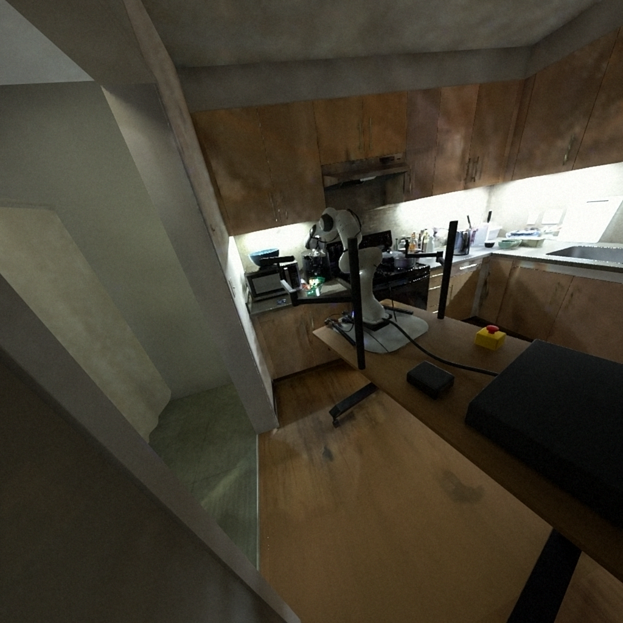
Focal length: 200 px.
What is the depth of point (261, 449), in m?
1.474
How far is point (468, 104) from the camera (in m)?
1.666
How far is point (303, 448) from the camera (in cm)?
143.5
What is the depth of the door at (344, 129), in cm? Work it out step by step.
True size ≈ 38.5 cm
Endpoints: (316, 133), (363, 128)
Size in pixels = √((363 − 316)² + (133 − 128)²) = 47 px
Distance from the camera = focal length × true size / size in pixels = 200 × 38.5 / 47 = 163.8 cm
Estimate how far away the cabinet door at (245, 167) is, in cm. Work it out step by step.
True size ≈ 40.1 cm
Endpoints: (214, 174), (268, 163)
Size in pixels = √((268 − 214)² + (174 − 163)²) = 55 px
Distance from the camera = focal length × true size / size in pixels = 200 × 40.1 / 55 = 145.8 cm
